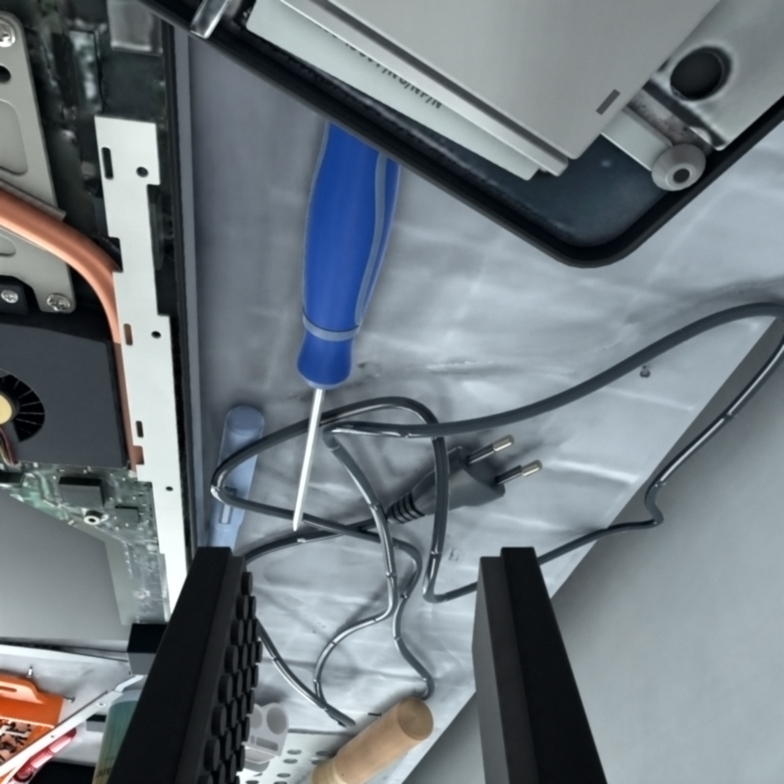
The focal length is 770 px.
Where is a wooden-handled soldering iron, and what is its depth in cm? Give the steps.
Location: (412, 717)
Edges: (359, 733), (385, 767)
Size in pixels = √((385 − 359)² + (767 − 733)²) = 43 px
Real size ≈ 2.4 cm
Distance from the camera = focal length × real size ÷ size in pixels = 770 × 2.4 ÷ 43 = 43.0 cm
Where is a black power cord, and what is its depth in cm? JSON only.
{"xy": [470, 484], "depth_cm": 27.7}
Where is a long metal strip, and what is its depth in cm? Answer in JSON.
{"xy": [24, 754], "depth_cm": 44.1}
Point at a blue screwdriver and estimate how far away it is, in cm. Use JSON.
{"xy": [340, 188], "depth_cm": 18.0}
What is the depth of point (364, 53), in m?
0.097
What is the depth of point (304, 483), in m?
0.269
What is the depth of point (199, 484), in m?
0.274
